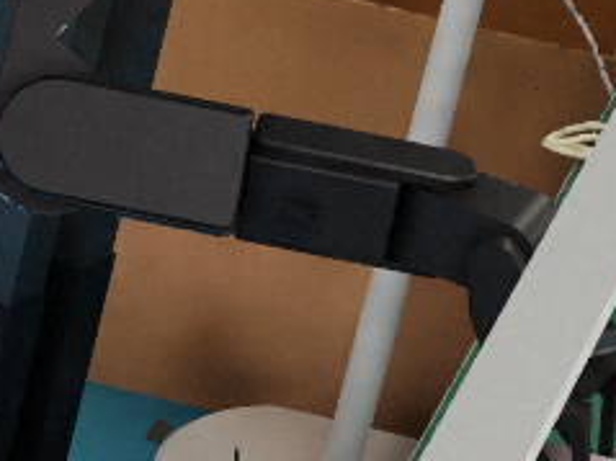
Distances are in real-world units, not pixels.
Between point column 547, row 140 and point column 465, row 70, the distance is 0.63 meters.
Of point column 465, row 70 and point column 50, row 158, the one nearer the lens is point column 50, row 158.
The distance from point column 305, row 166 to point column 581, row 441 is 0.26 meters.
The depth at point column 112, row 197 is 4.15 meters.
Along the camera's viewing axis, point column 547, row 140 is 4.84 meters out.
From the lens, point column 305, row 166 is about 4.19 meters away.
